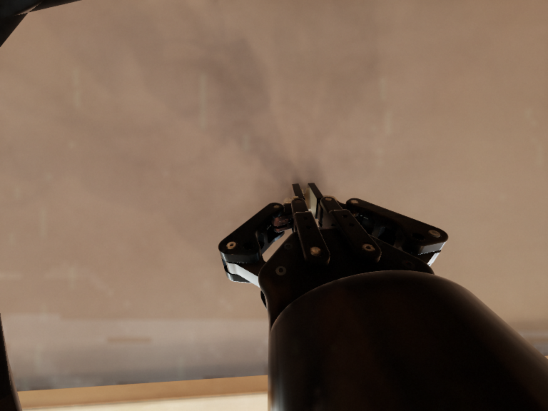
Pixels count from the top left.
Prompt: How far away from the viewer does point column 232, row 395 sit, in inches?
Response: around 6.0in

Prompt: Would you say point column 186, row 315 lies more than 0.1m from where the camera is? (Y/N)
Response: Y

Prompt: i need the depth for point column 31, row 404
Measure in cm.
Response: around 15.4cm

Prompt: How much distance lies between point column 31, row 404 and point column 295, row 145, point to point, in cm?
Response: around 37.2cm

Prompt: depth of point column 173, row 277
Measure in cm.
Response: around 17.9cm

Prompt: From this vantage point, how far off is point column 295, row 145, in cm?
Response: around 19.3cm

